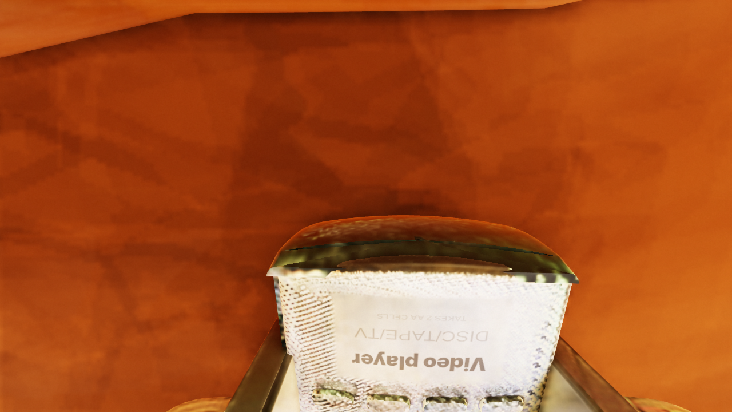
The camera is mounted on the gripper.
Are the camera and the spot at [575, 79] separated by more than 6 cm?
Yes.

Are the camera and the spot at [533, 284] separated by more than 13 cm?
No.

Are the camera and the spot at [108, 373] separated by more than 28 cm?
No.

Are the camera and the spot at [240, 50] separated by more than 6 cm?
Yes.

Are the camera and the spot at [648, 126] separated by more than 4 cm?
Yes.

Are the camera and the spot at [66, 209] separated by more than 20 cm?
No.

